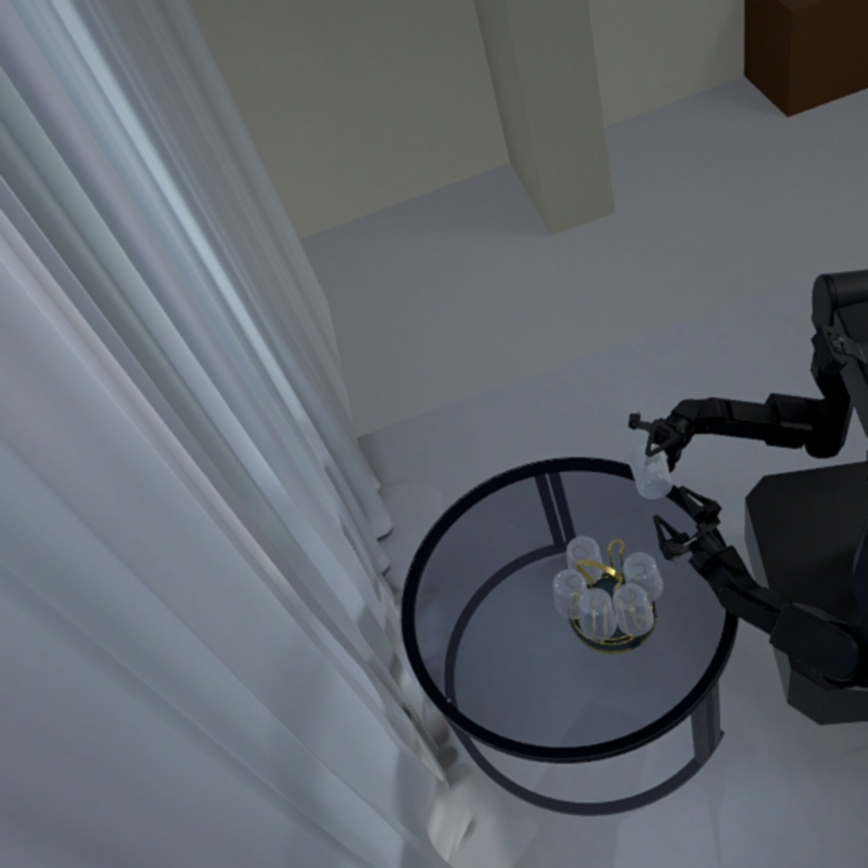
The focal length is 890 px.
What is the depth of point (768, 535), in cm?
226.9
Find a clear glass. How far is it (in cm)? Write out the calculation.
Pixel: (653, 467)
Opposite edges: (643, 445), (659, 497)
Size in pixels = √((659 - 643)² + (497 - 445)²) = 54 px
Physical size ≈ 11.7 cm
Depth = focal length · physical size / size in pixels = 890 · 11.7 / 54 = 192.8 cm
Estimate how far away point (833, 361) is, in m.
1.567
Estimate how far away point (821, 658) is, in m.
1.522
